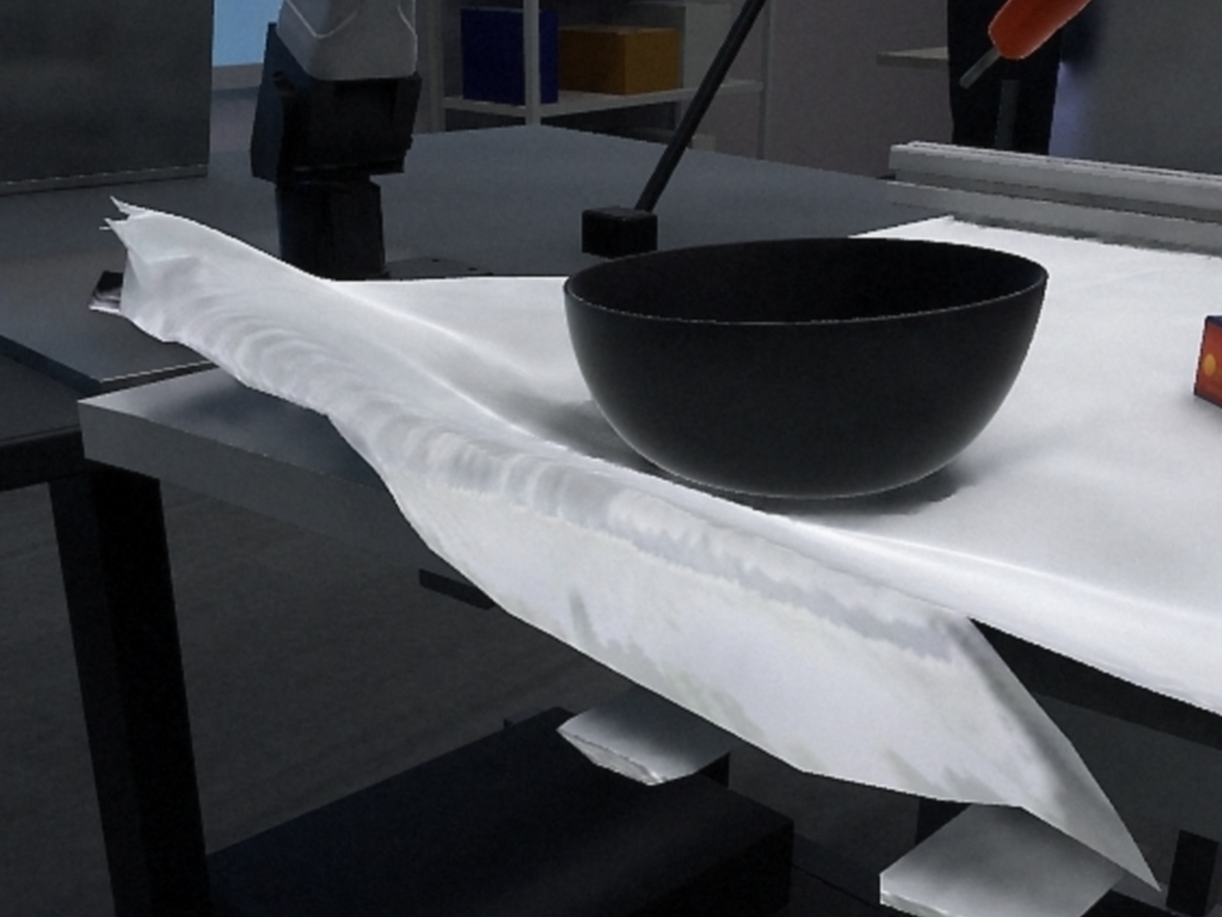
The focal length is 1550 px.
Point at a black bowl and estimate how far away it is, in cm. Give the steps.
Pixel: (697, 342)
Edge pixels: (580, 367), (1020, 367)
Apparent size = 1020 − 580 = 440 px
Actual size ≈ 14.7 cm
Depth = focal length × actual size / apparent size = 1550 × 14.7 / 440 = 51.8 cm
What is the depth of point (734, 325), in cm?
47.8
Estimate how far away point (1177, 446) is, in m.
0.60
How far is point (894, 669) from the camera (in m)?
0.38
